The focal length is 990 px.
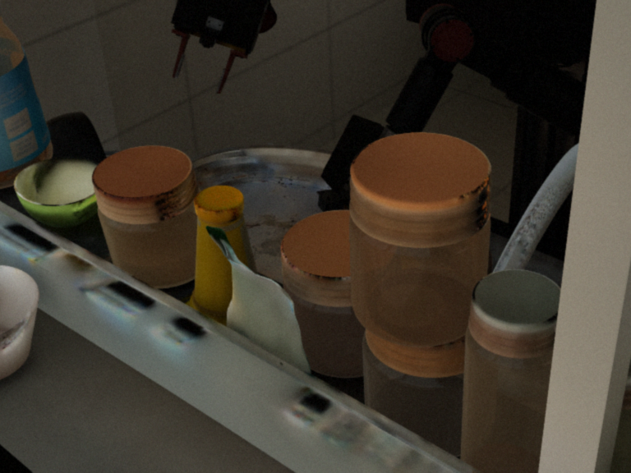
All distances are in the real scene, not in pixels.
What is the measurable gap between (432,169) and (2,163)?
0.40m

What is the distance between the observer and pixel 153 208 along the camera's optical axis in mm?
592

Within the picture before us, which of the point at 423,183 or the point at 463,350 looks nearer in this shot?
the point at 423,183

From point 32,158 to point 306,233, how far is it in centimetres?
28.9

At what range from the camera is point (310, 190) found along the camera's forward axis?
4.443 feet

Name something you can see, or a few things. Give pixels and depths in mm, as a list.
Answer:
- stacked jar [410,233]: 421 mm
- pale packet [264,305]: 527 mm
- little green bowl [51,179]: 713 mm

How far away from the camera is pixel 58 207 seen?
66.3cm

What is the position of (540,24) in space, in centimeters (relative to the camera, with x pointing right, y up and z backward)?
(32.6, 30.8, -144.0)

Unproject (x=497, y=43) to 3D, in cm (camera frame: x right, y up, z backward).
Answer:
(20.7, 21.9, -112.8)

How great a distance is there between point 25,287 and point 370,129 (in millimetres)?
612

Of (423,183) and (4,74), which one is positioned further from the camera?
(4,74)

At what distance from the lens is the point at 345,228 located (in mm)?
546

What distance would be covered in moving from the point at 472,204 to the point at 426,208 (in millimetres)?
22

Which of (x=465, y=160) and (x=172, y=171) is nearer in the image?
(x=465, y=160)

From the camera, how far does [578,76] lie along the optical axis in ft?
5.81

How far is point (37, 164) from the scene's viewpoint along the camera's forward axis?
2.309ft

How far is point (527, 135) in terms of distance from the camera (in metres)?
1.88

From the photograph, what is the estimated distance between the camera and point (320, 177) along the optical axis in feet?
4.49
